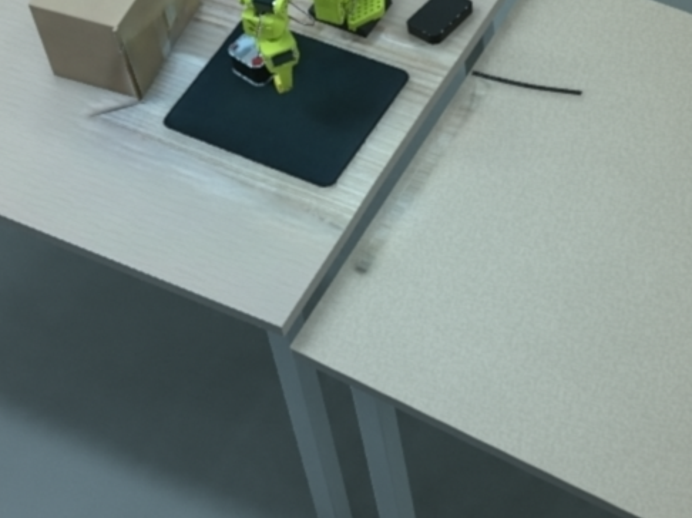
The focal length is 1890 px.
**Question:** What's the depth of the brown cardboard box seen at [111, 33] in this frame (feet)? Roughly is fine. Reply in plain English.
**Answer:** The distance between the lens and the brown cardboard box seen at [111, 33] is 9 feet.

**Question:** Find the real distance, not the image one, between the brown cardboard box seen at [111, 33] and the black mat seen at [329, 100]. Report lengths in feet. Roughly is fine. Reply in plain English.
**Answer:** The segment joining the brown cardboard box seen at [111, 33] and the black mat seen at [329, 100] has a length of 1 foot.

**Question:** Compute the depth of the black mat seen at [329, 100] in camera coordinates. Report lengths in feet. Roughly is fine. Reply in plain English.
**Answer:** The black mat seen at [329, 100] lies at roughly 9 feet from the camera.

